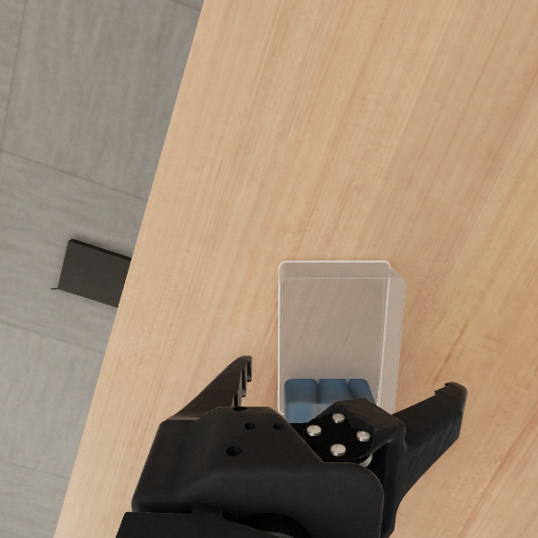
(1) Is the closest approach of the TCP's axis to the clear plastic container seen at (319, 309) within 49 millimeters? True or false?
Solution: true
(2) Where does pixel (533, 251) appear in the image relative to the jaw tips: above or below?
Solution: Pixel (533, 251) appears above the jaw tips in the image.
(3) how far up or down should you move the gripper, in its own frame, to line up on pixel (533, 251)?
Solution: Shift 0.05 meters up.
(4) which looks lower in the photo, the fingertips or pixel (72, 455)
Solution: In the photo, pixel (72, 455) appears lower than the fingertips.
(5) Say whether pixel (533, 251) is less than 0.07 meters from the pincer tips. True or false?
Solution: false
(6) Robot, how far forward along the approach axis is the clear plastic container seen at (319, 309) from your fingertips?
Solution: Something like 0.02 meters.
